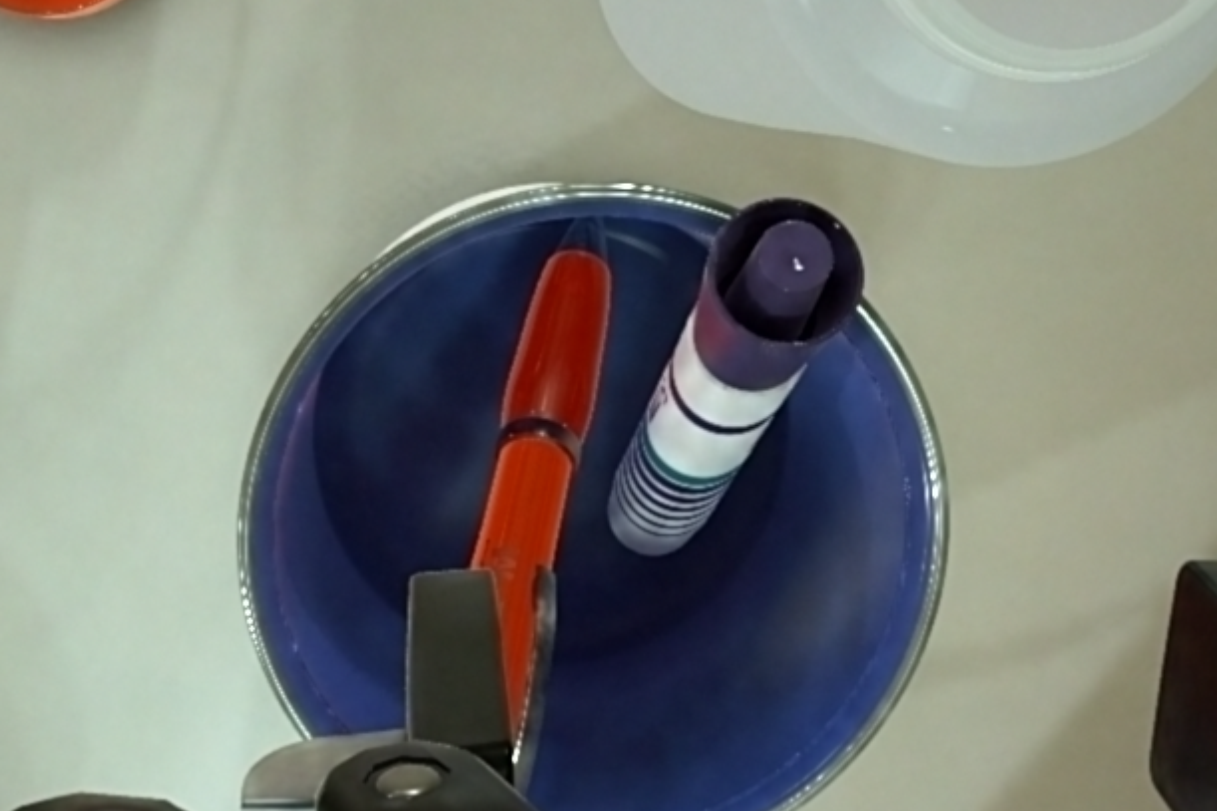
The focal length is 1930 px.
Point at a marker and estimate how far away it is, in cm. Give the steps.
Location: (698, 443)
Edges: (643, 416), (738, 468)
Size in pixels = √((738 − 643)² + (468 − 416)²) = 108 px
Real size ≈ 1.6 cm
Distance = focal length × real size ÷ size in pixels = 1930 × 1.6 ÷ 108 = 28.6 cm
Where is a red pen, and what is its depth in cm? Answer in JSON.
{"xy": [562, 363], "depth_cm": 30.3}
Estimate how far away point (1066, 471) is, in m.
0.35
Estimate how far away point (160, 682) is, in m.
0.36
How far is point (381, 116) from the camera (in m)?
0.33
